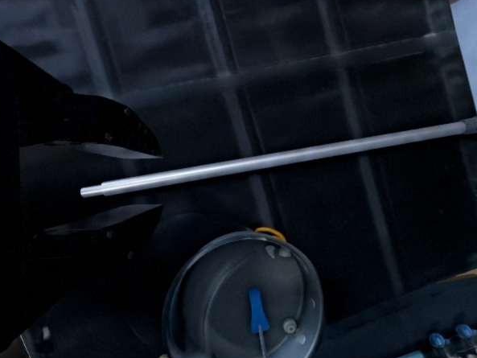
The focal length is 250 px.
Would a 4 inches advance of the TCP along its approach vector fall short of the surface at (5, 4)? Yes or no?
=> No.
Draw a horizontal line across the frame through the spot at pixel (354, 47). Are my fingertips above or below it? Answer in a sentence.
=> In the frame, the fingertips are below the spot at pixel (354, 47).
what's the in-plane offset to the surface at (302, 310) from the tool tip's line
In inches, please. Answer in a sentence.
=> That's 5 inches right and 6 inches down.
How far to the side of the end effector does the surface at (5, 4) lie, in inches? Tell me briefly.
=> Maybe 7 inches left.
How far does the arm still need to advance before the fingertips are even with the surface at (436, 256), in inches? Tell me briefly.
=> 6 inches ahead.
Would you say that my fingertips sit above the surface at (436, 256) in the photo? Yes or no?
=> Yes.
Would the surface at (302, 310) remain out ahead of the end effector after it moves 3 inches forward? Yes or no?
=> Yes.
